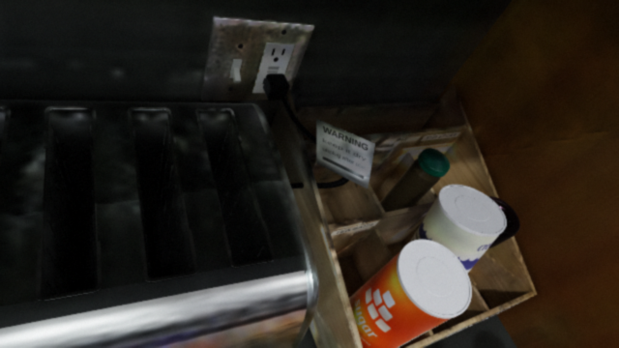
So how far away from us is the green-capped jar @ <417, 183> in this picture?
48.2 centimetres, roughly.
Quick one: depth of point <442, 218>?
The camera is 42.2 centimetres from point <442, 218>.
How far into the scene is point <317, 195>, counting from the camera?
Looks like 43.7 centimetres.
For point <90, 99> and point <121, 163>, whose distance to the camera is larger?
Looks like point <90, 99>.
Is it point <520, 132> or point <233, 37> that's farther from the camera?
I'd go with point <520, 132>.
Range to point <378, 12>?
Depth: 45.2 centimetres.
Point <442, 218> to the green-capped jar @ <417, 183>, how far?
It comes to 7.1 centimetres.
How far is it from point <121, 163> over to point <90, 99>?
Roughly 14.5 centimetres in a straight line.
